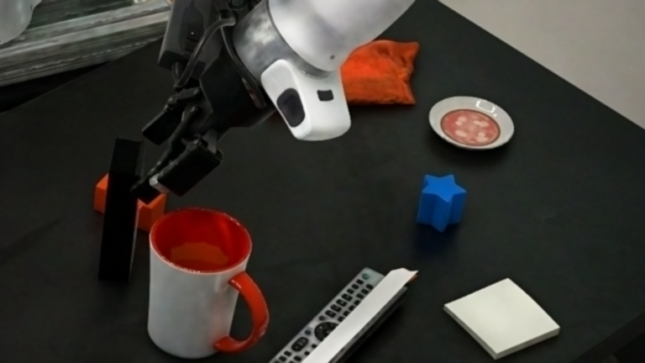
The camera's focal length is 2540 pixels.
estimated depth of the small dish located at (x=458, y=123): 8.6 ft
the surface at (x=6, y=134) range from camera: 8.2 ft
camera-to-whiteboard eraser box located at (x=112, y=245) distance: 7.6 ft
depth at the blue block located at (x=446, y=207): 8.1 ft
